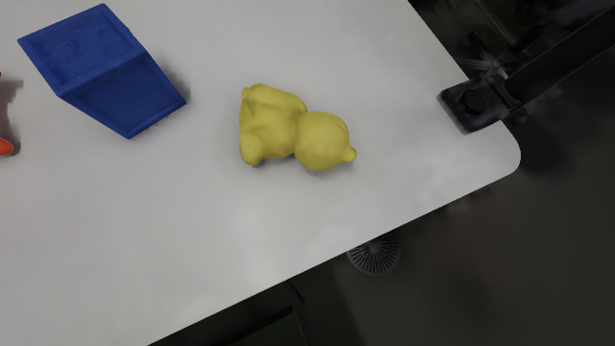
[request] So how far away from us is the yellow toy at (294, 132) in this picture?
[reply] Its depth is about 15cm.
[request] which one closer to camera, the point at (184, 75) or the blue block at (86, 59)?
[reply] Pretty sure it's the blue block at (86, 59).
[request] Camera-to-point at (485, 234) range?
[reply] I'd estimate 91cm.
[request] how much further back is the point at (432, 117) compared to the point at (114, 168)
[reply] The point at (432, 117) sits 3cm further back.
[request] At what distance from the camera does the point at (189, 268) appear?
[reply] I'd say 14cm.
